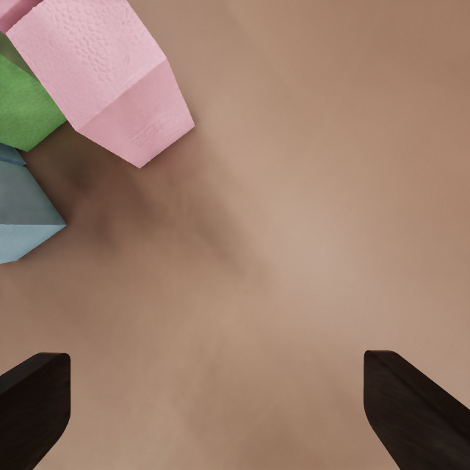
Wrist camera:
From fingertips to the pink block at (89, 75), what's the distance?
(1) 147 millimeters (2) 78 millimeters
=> (1) 147 millimeters
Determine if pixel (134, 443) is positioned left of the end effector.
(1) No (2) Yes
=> (2) Yes
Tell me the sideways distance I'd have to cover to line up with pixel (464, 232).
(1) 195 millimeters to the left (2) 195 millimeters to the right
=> (2) 195 millimeters to the right
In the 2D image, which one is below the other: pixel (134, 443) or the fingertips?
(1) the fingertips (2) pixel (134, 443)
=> (2) pixel (134, 443)
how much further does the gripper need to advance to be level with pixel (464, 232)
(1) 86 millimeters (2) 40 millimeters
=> (1) 86 millimeters
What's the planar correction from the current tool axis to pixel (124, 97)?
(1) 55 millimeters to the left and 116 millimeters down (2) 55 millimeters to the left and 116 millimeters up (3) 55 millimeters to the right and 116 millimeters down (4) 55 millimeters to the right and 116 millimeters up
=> (2) 55 millimeters to the left and 116 millimeters up
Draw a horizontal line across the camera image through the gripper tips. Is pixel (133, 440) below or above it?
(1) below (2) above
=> (1) below
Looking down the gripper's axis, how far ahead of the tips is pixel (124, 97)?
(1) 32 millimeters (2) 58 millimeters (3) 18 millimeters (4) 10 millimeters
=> (1) 32 millimeters
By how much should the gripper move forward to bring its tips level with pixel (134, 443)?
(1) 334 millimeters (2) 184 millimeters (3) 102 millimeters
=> (3) 102 millimeters
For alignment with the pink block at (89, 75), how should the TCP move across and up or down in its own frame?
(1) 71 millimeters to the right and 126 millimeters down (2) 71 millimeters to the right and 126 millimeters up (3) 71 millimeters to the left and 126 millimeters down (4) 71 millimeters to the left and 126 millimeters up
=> (4) 71 millimeters to the left and 126 millimeters up
